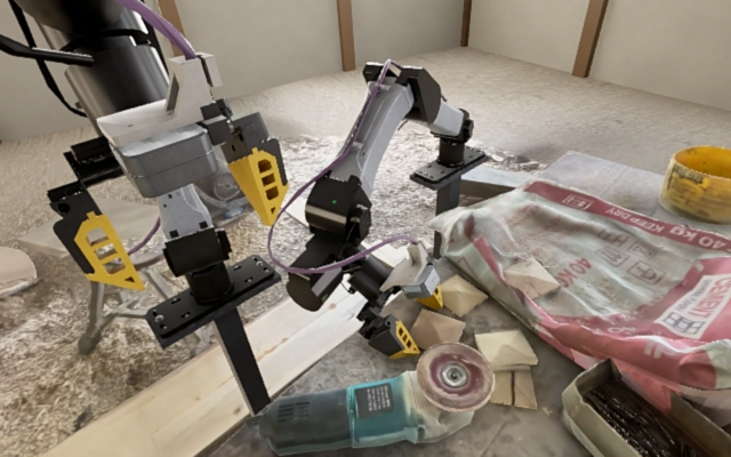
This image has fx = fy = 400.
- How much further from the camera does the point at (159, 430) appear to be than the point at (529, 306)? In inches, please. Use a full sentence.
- The range offset of the point at (159, 430) beyond the point at (529, 306) is 26.0 in.
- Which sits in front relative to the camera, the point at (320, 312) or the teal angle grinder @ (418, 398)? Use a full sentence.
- In this photo, of the point at (320, 312) and the teal angle grinder @ (418, 398), the one closer to the camera is the teal angle grinder @ (418, 398).
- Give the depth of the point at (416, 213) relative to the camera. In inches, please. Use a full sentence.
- In camera coordinates, the point at (416, 213) has a depth of 88.0 in.
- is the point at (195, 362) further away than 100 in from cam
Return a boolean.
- false
